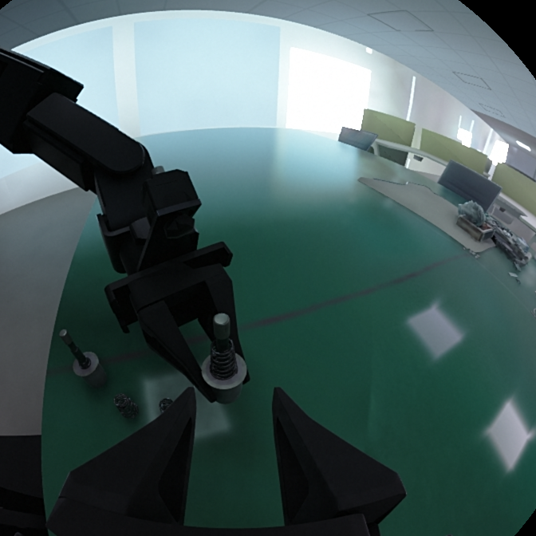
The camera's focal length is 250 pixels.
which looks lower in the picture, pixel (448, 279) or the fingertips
the fingertips
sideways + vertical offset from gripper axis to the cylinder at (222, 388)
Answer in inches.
left by 0.3 in and down by 0.9 in
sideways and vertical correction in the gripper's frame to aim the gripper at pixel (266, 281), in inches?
right by 1.8 in and down by 1.2 in
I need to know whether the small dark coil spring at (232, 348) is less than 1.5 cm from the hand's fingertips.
no
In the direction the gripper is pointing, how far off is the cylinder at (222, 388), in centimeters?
3.2 cm
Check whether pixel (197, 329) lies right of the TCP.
no
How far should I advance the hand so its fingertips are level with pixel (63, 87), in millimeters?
154 mm
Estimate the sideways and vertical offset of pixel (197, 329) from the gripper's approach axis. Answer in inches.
left by 1.8 in and down by 2.5 in
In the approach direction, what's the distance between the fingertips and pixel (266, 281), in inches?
10.4 in
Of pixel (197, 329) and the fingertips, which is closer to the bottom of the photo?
the fingertips
